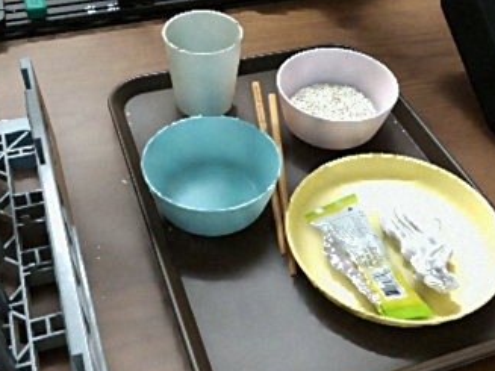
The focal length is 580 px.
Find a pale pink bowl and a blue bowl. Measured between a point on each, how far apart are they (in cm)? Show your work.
Pale pink bowl: at (288, 84), depth ≈ 60.1 cm
Blue bowl: at (242, 165), depth ≈ 54.9 cm
Gap across the image ≈ 10.3 cm
Depth gap = 60.1 - 54.9 = 5.2 cm
Straight-line distance = sqrt(gap across the image^2 + depth gap^2) = sqrt(10.3^2 + 5.2^2) = 11.5 cm
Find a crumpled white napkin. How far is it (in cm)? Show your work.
Pixel: (421, 235)
Opposite edges: (403, 254), (441, 229)
Size in the image = sqrt((441 - 403)^2 + (254 - 229)^2) = 45 px
Actual size ≈ 3.9 cm
Depth = focal length * actual size / size in the image = 580 * 3.9 / 45 = 50.3 cm
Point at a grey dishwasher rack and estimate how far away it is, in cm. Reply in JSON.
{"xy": [14, 155], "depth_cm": 54.6}
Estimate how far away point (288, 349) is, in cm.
43.7
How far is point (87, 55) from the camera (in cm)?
67.6
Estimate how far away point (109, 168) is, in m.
0.558
